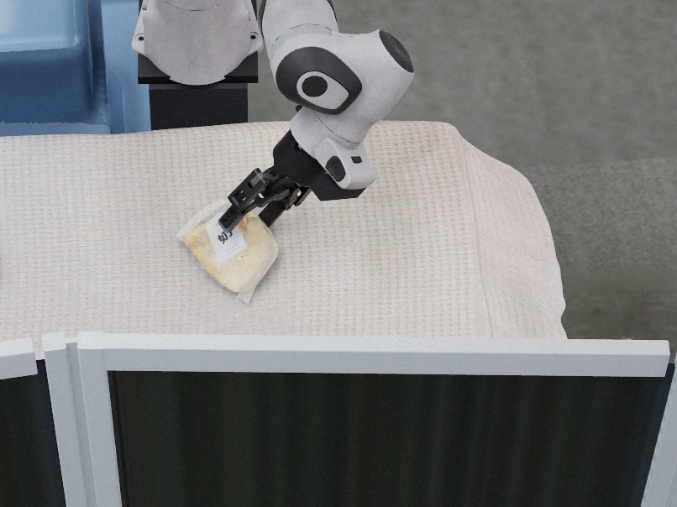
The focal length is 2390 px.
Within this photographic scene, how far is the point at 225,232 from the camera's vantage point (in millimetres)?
3152

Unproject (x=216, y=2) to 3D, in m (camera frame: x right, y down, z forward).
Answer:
(-0.168, -0.344, 3.277)

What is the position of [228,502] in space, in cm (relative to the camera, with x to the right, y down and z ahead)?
(-9.8, 22.4, 214.3)

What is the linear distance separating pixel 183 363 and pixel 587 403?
0.343 m

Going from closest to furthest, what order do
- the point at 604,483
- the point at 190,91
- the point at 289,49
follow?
the point at 604,483, the point at 289,49, the point at 190,91

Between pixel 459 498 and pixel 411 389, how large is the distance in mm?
190

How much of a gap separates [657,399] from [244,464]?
0.365 meters

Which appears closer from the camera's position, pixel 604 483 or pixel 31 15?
pixel 604 483

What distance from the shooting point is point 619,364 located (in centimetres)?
194.6

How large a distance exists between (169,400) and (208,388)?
39mm

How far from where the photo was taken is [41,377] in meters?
1.962

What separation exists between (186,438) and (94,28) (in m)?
1.564

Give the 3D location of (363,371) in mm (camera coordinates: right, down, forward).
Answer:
(20, 96, 1953)

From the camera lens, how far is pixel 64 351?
1.924 meters

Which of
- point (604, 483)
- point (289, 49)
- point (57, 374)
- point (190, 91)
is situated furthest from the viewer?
point (190, 91)

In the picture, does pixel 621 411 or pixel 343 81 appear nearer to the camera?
pixel 621 411

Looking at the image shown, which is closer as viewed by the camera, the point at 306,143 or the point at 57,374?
the point at 57,374

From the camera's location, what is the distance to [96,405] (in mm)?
1993

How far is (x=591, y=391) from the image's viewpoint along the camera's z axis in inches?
78.40

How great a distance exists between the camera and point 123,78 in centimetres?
385.1

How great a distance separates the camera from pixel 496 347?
1.935 metres

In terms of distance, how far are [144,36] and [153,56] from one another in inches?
1.25

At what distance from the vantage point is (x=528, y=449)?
6.788ft
